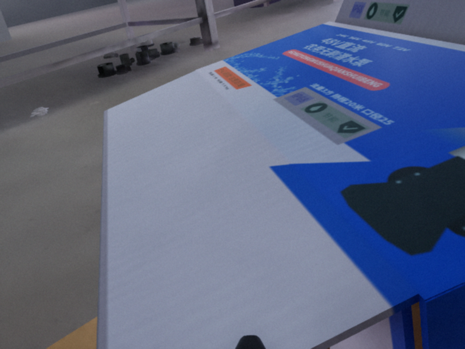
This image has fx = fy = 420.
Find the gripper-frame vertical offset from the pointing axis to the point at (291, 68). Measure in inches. 2.0 inches up
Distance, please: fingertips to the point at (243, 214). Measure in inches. 3.9 inches
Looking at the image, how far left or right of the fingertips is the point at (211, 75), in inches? 1.5 inches to the left
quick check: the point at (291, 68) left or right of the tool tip right
